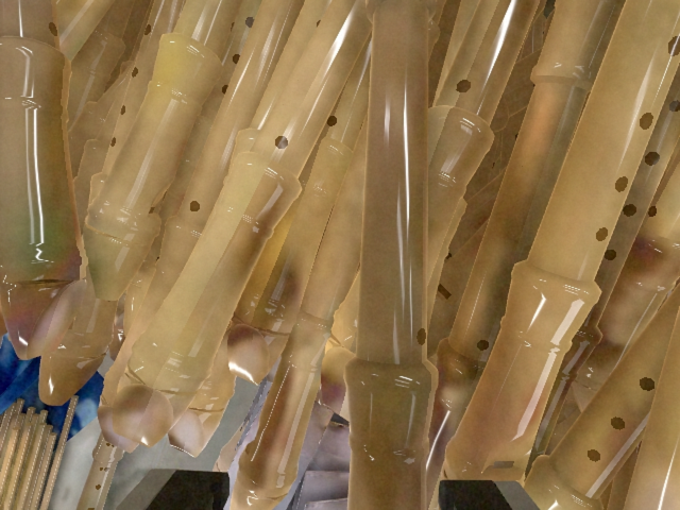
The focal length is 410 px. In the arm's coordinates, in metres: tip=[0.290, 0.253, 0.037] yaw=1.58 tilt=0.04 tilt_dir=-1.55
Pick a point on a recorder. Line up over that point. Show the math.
Recorder: pixel (388, 383)
Spot straight below the gripper: (346, 382)
Offset right in the image ≈ 0.013 m
Offset up in the image ≈ 0.014 m
Image right, in the arm's axes = (cos(yaw), sin(yaw)) = (cos(1.58), sin(1.58)) = (-0.009, 1.000)
Image up, in the arm's axes = (-sin(yaw), cos(yaw)) = (-1.000, -0.009)
Move = offset right · image right + offset up · image up = 0.013 · (-0.009, 1.000) + 0.014 · (-1.000, -0.009) = (-0.014, 0.013) m
New position = tip + move = (0.290, 0.253) + (-0.014, 0.013) = (0.276, 0.266) m
Length of the move = √((-0.014)² + 0.013²) = 0.019 m
Lined up to begin with (within 0.02 m)? 0.019 < 0.02, so yes
